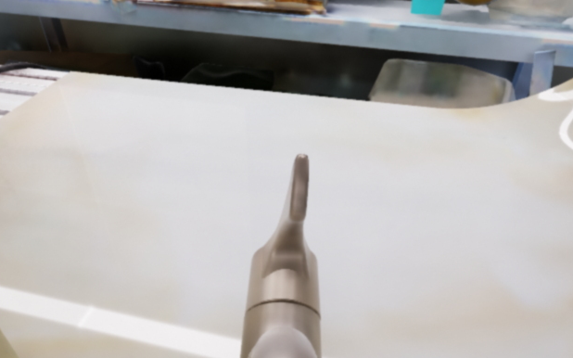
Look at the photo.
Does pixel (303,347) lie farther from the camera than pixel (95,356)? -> No.
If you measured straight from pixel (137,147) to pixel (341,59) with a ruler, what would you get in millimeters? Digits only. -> 1360
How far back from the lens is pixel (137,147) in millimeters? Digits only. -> 353
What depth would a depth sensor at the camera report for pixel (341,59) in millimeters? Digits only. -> 1612
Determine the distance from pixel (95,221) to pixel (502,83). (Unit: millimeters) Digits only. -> 1298
